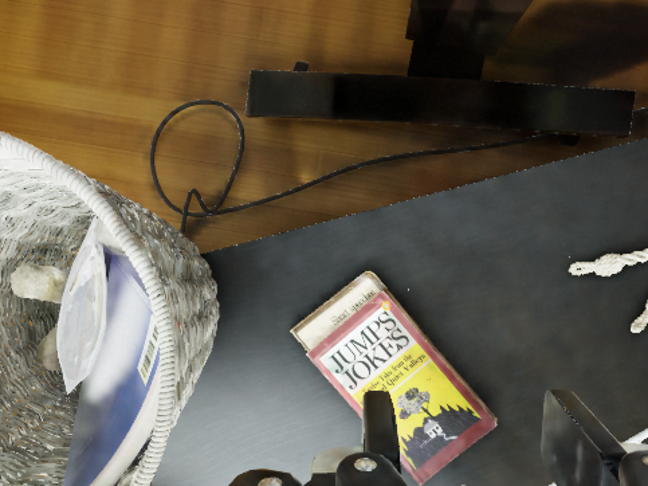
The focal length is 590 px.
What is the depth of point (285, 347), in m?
0.618
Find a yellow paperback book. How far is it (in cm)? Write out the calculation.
Pixel: (434, 424)
Edges: (346, 320), (460, 454)
Apparent size = √((460 - 346)² + (454 - 320)²) = 176 px
True size ≈ 17.8 cm
Distance = focal length · true size / apparent size = 590 · 17.8 / 176 = 59.7 cm
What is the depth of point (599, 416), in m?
0.619
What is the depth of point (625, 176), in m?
0.603
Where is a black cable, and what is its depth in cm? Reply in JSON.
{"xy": [234, 173], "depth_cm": 104.8}
